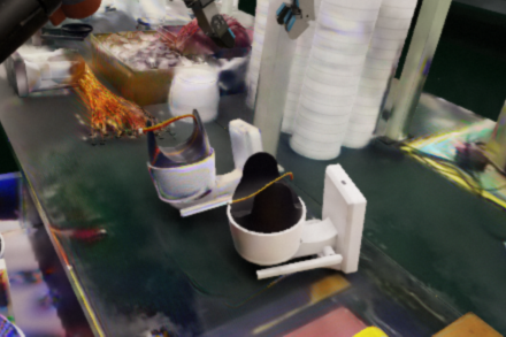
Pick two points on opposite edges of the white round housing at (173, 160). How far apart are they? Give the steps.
Actual size ≈ 10.5 cm
Edges: (148, 170), (210, 146)
Size in the image = sqrt((210 - 148)^2 + (170 - 146)^2) = 66 px
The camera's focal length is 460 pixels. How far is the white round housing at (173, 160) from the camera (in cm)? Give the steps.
Depth = focal length * actual size / size in the image = 460 * 10.5 / 66 = 73.2 cm
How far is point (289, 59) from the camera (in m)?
0.807
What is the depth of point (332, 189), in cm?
67.6
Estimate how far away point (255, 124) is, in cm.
87.6
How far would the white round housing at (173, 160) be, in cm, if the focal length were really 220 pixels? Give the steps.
Depth = focal length * actual size / size in the image = 220 * 10.5 / 66 = 35.0 cm
